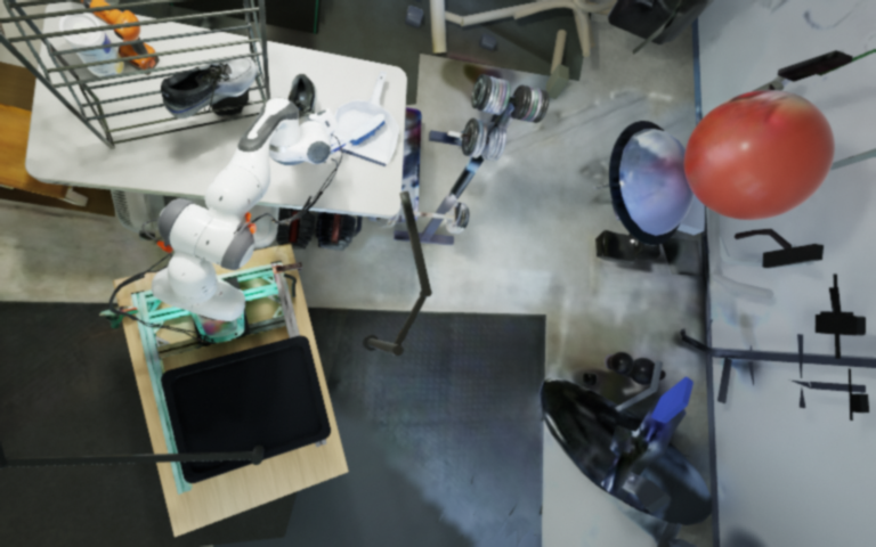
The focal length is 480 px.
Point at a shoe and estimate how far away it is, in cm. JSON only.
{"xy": [202, 89], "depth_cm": 136.7}
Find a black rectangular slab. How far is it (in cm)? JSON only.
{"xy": [233, 384], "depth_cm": 160.0}
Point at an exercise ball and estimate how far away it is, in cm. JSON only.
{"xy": [775, 176], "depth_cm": 197.2}
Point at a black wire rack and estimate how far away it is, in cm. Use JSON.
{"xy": [252, 50], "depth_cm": 160.1}
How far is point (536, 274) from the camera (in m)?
3.01
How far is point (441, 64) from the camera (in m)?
2.92
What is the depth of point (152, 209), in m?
1.99
